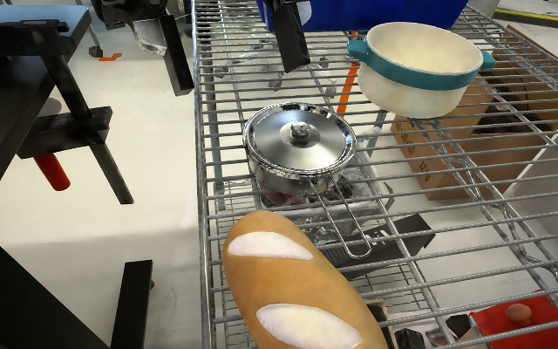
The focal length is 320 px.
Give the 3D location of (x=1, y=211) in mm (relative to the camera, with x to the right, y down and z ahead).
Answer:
(-921, 123, 1077)

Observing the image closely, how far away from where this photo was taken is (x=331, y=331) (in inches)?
5.89

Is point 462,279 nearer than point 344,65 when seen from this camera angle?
Yes

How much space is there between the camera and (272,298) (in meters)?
0.163

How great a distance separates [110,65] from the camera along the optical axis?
177.2 cm

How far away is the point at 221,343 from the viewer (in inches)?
33.28

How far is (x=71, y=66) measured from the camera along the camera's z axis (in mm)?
1733

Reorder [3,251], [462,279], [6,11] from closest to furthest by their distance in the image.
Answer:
[462,279]
[3,251]
[6,11]

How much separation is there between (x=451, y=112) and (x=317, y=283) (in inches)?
44.22

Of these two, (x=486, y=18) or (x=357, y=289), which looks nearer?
(x=486, y=18)

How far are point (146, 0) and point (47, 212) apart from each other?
118.8cm

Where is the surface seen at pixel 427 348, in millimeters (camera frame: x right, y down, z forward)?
(272, 319, 595)

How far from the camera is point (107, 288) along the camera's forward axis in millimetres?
924

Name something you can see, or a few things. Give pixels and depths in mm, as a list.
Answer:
- brown bread loaf (268,290): 165 mm
- silver pan (299,140): 275 mm

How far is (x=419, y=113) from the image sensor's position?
1.151ft

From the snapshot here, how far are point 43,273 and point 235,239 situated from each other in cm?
102.5

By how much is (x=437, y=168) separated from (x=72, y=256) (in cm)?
124.7

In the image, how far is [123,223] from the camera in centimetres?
107.7
